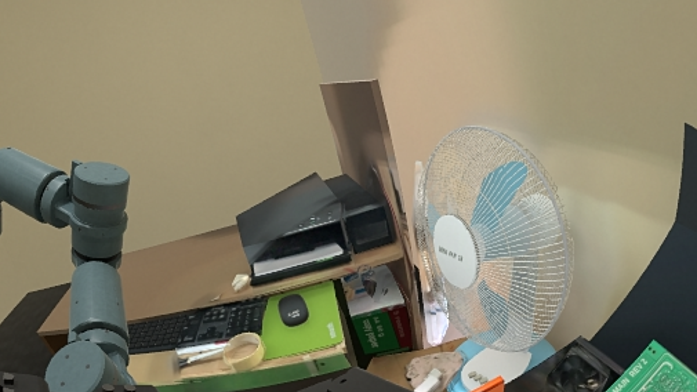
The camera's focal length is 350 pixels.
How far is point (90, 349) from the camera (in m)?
0.225
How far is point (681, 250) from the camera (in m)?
0.285
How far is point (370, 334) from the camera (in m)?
0.844
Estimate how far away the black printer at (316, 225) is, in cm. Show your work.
Real size ≈ 34.2 cm
Edge pixels: (243, 246), (383, 206)
Apparent size = sqrt((383 - 243)^2 + (246 - 206)^2) = 146 px
Depth = focal length * real size / apparent size = 350 * 34.2 / 146 = 82.0 cm
